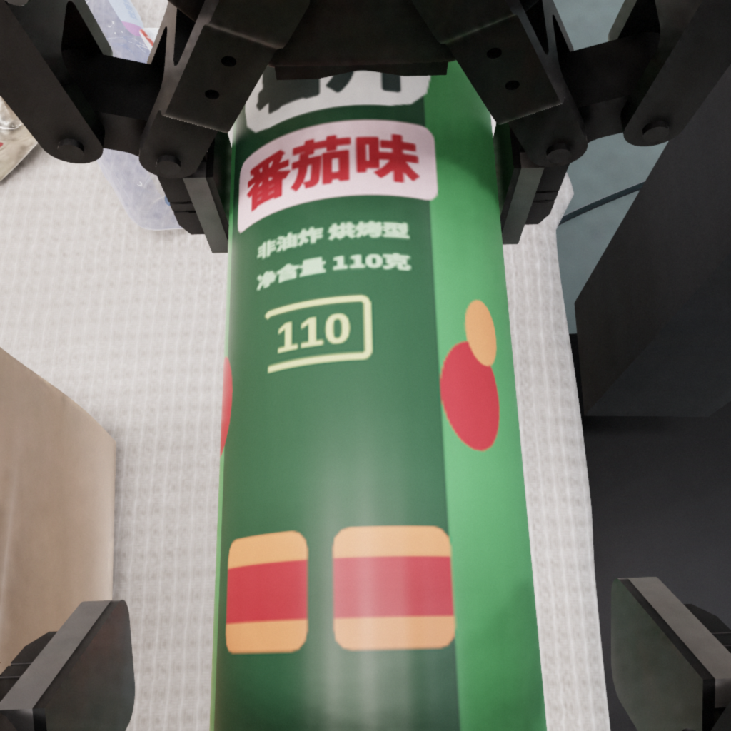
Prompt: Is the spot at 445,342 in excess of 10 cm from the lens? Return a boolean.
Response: true

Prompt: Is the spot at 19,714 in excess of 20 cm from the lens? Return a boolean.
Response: false

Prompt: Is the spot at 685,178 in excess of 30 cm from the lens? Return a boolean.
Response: true

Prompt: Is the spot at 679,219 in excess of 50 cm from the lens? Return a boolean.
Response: true

